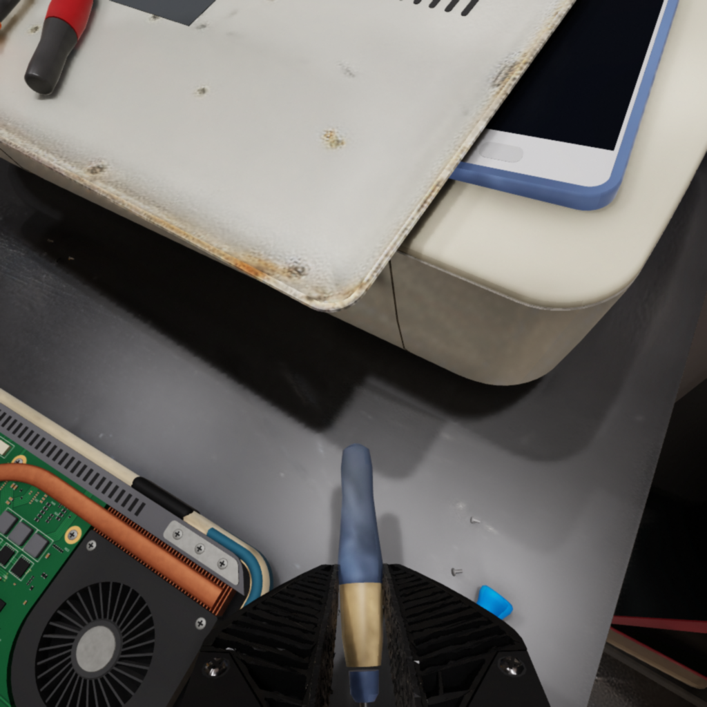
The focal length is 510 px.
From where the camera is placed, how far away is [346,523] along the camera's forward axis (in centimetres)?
15.9

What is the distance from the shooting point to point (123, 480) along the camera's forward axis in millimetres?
230

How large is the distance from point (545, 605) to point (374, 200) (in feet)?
0.582

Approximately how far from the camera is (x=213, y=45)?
0.683 feet

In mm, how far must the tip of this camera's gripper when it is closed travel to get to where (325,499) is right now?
82

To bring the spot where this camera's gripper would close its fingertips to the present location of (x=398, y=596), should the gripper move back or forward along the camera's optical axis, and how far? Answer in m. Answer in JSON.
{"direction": "back", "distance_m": 0.027}

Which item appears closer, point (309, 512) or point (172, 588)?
point (172, 588)

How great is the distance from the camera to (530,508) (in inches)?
9.00

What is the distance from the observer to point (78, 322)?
300 millimetres

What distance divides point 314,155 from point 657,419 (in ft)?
0.652

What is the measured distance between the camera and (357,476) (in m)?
0.165

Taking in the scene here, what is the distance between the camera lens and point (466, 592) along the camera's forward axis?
8.50 inches

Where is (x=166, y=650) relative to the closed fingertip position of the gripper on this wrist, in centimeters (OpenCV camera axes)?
(-7.4, 4.5, 3.7)

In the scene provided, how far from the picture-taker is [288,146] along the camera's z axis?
6.98 inches

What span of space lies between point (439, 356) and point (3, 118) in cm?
20.6

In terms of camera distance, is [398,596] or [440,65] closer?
[398,596]

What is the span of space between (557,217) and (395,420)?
0.130 metres

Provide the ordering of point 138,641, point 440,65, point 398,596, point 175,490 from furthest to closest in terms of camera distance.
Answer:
point 175,490 > point 138,641 > point 440,65 > point 398,596

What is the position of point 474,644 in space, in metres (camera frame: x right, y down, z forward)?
(0.026, 0.064, 0.111)

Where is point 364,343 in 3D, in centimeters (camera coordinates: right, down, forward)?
(0.6, -0.5, 27.5)

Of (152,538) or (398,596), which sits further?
(152,538)

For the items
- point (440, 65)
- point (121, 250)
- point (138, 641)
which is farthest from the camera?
point (121, 250)

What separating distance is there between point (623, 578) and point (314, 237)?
189 millimetres

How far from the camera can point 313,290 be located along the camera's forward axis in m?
0.146

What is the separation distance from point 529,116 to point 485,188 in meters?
0.030

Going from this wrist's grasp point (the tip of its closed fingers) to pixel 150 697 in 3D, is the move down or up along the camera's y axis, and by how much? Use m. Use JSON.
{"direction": "down", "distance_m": 0.059}

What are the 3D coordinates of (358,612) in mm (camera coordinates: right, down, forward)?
(1, 75, 145)
